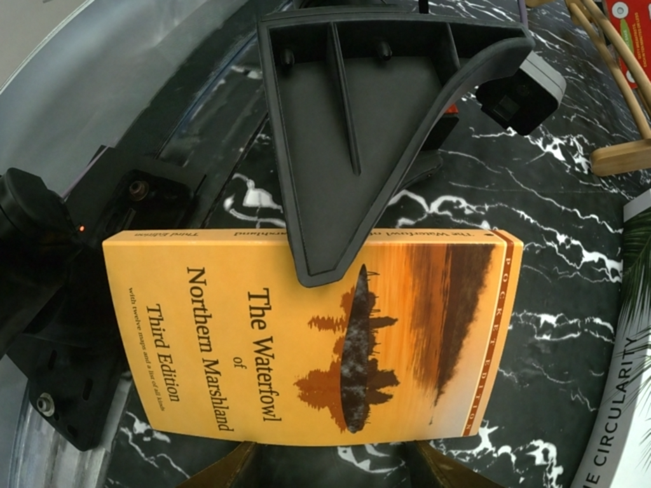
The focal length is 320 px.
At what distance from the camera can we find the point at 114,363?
160 mm

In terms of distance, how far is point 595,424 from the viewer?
0.477 ft

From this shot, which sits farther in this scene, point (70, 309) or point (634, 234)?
point (634, 234)

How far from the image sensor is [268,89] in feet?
0.271

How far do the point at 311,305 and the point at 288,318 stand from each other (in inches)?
0.42

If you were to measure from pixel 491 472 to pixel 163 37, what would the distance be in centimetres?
50.6

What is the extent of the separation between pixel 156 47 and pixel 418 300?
0.374m

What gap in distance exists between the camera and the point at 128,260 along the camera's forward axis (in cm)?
11.7

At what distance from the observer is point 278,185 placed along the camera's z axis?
213mm

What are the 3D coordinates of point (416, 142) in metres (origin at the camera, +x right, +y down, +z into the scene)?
(0.027, -0.030, 0.089)

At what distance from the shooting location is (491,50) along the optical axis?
0.086 m

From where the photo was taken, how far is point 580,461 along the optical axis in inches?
5.47

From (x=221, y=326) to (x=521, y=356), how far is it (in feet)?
0.581

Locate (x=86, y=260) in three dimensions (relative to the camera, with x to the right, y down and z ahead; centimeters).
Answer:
(-12.5, 0.9, 13.7)

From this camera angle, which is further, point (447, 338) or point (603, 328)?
point (603, 328)

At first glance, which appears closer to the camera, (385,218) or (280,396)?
(280,396)

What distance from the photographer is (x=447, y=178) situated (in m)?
0.216
